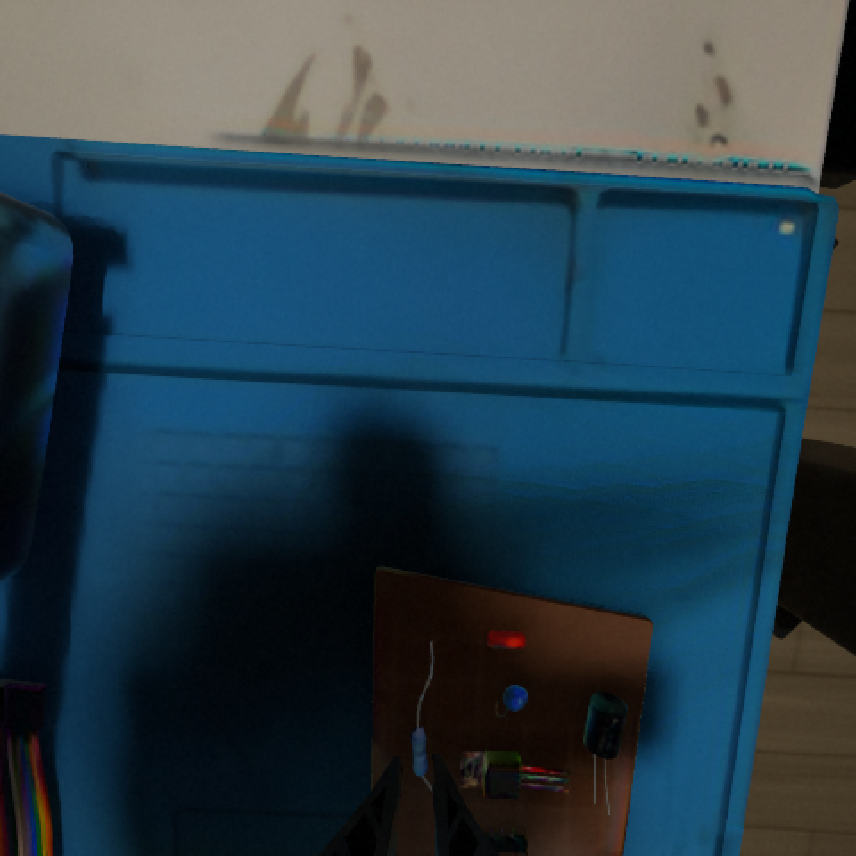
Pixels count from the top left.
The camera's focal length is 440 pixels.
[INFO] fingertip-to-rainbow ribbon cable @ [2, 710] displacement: 11cm left, 1cm up, 1cm forward
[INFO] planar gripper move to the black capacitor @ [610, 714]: 5cm right, 1cm up
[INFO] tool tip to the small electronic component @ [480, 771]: 2cm
